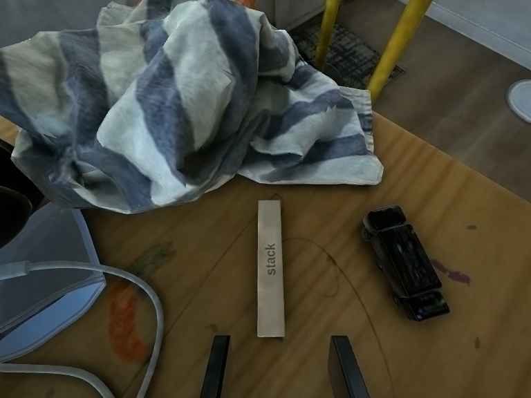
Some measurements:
From the fingertips, the nearer of the white charging cable at pixel (10, 267) and the wooden block at pixel (269, 226) is the wooden block.
Relative to the jaws, the side-to-side position of the black toy vehicle at pixel (413, 289) is eight centimetres right.
In the photo, the point at (42, 101) is found to the left of the gripper.
The forward offset of the black toy vehicle at pixel (413, 289) from the gripper's fingertips along the gripper's axis is three centimetres.
Compared with the fingertips, the point at (97, 145) sits off to the side by nine centimetres left.
The point at (481, 199) is positioned to the gripper's right.
In the gripper's frame, the point at (481, 199) sits relative to its pointing line, up or down, at four centimetres up.
